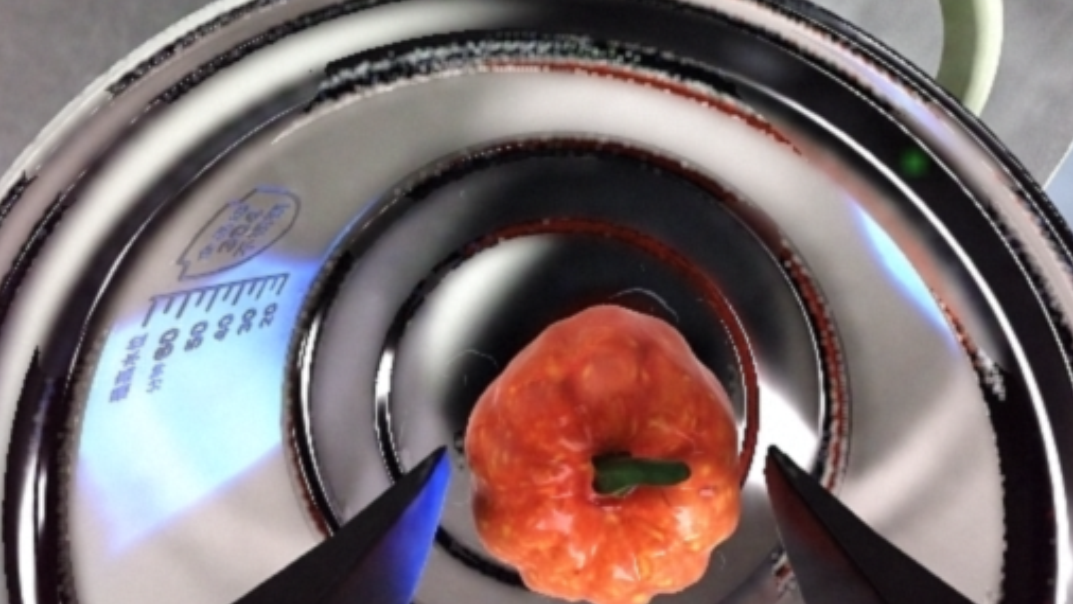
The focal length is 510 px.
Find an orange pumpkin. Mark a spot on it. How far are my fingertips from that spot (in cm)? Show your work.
Where the fingertips would meet: at (607, 462), depth ≈ 14.4 cm
Orange pumpkin: at (607, 429), depth ≈ 12.3 cm
Forward = object depth - fingertip depth = 12.3 - 14.4 = -2.1 cm
Right of the fingertips ≈ 0.0 cm
Down from the fingertips ≈ -1.7 cm
Distance = √(forward² + right² + down²) = √((-2.1)² + 0.0² + (-1.7)²) = 2.7 cm
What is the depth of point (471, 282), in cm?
17.9
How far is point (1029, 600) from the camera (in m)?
0.102
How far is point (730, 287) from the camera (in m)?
0.176
